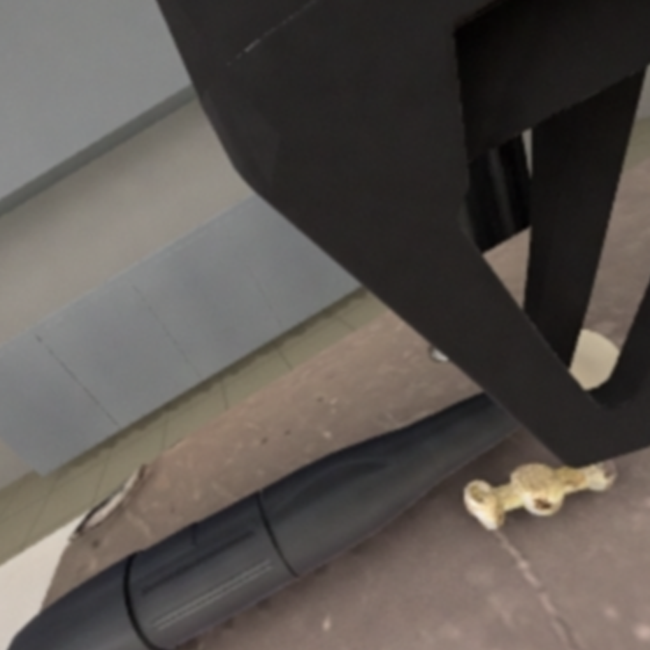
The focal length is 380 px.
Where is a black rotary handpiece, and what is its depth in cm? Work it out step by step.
Position in the image: (333, 495)
Edges: (202, 520), (253, 605)
Size in the image = √((253 - 202)² + (605 - 520)²) = 99 px
True size ≈ 2.5 cm
Depth = focal length × true size / size in the image = 380 × 2.5 / 99 = 9.6 cm
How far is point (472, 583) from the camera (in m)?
0.086
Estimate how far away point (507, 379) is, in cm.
5.3
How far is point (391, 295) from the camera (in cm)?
3.9
